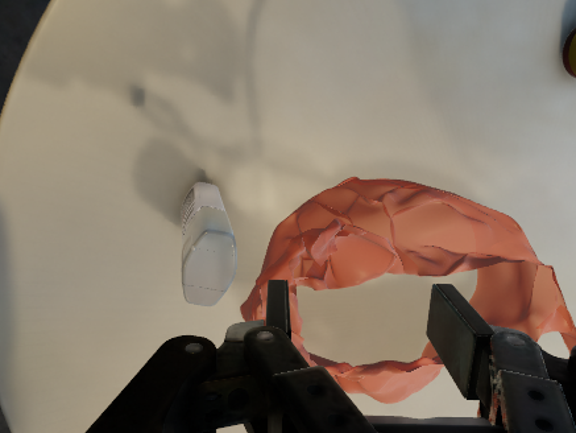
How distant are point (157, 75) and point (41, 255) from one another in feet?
0.532

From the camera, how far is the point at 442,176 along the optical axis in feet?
1.317

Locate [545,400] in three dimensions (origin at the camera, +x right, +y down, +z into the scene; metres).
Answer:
(0.051, 0.037, 0.093)

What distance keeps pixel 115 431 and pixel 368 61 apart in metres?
0.330

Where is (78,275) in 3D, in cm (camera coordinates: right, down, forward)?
(-16.5, 4.6, 35.6)

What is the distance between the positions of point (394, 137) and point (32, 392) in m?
0.368

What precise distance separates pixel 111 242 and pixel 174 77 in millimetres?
136

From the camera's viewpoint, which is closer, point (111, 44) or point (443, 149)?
point (111, 44)

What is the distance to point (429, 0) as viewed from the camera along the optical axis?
353mm

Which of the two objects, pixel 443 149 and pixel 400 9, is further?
pixel 443 149

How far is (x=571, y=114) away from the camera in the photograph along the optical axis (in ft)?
1.351

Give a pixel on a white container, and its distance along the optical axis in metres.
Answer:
[208, 197], 0.310 metres

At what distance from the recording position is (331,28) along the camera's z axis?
1.126ft

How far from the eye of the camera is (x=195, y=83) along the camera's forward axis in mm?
333

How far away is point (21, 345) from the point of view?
1.191ft

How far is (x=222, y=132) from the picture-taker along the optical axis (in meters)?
0.348

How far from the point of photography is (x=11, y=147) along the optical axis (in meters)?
0.319
